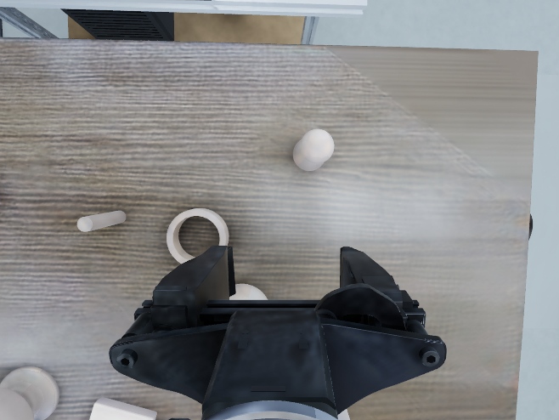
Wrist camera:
| depth margin the wooden ring at (172,229) over the thin wooden dowel at (86,225) | 4cm |
| viewer distance to the surface at (131,328) | 12cm |
| the surface at (463,409) camera range | 28cm |
| the surface at (323,189)/the surface at (306,345) farther from lens | the surface at (323,189) |
| distance camera to the surface at (405,76) | 26cm |
| the thin wooden dowel at (86,225) to the wooden ring at (172,229) dist | 5cm |
| the surface at (134,208) depth from viewpoint | 27cm |
| true distance the surface at (131,328) to the surface at (323,189) | 18cm |
